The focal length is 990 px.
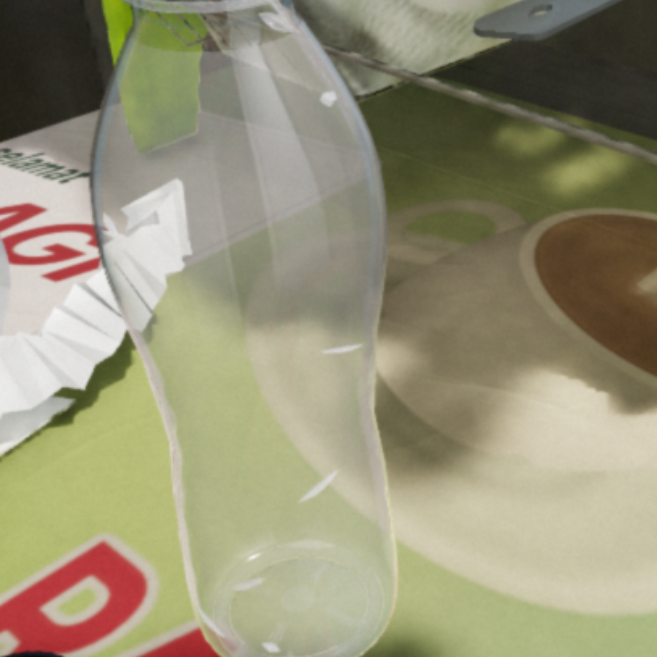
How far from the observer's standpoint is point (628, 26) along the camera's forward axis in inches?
35.32

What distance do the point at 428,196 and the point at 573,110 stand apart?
0.158 m

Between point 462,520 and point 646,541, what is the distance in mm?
64

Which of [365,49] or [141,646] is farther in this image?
[365,49]

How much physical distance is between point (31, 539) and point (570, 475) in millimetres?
193

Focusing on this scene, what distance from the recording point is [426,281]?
1.582ft

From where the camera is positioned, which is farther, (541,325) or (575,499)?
(541,325)

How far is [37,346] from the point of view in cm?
38.2

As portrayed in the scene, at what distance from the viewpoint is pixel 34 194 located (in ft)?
1.945

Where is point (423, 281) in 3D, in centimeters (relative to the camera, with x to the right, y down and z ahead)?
(4.6, -2.2, 48.2)

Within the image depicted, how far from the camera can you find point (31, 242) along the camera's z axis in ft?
1.778

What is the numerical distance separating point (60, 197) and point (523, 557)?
0.371 meters

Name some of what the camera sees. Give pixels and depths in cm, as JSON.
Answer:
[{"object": "clear plastic bottle", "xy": [272, 238], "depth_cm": 20.7}]

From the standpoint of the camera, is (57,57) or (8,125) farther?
(8,125)

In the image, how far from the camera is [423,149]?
0.617 meters

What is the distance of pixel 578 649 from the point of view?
0.944 ft

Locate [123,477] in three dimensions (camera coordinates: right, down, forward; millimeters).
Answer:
(-76, 56, 375)

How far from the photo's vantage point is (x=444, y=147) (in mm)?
617
